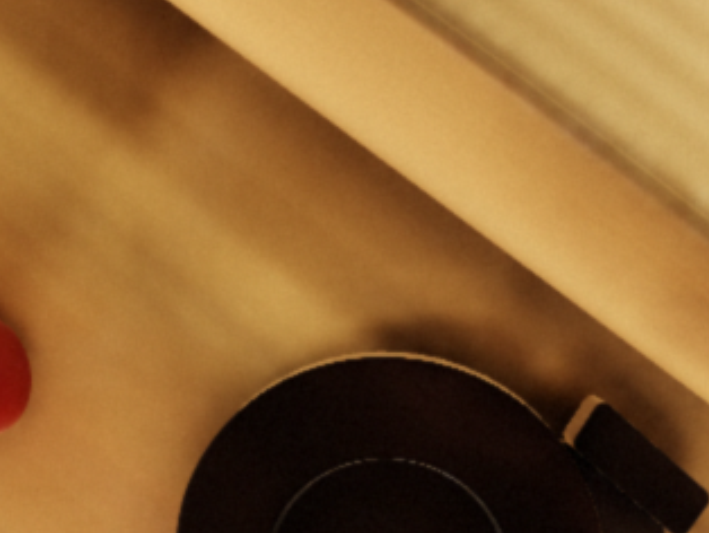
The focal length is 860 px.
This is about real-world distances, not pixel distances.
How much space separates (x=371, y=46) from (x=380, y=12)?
0.011 m

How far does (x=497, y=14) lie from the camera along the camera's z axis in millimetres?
44

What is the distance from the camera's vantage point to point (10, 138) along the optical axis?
13.5 centimetres

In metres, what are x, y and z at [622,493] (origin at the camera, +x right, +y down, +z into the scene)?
(0.039, 0.034, 0.121)

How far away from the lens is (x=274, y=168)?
0.431ft

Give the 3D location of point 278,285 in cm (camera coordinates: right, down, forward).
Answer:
(-1.2, 0.3, 13.1)

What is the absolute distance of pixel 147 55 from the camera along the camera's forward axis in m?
0.133

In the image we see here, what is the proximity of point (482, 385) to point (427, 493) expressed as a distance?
0.059 ft

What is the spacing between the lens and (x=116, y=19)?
0.134m

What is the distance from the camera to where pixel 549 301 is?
5.03 inches

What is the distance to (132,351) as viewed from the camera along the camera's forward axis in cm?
13.3

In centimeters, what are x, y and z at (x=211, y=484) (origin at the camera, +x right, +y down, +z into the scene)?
(-2.1, 3.1, 11.9)

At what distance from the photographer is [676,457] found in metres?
0.126

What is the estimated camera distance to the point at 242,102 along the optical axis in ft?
0.433
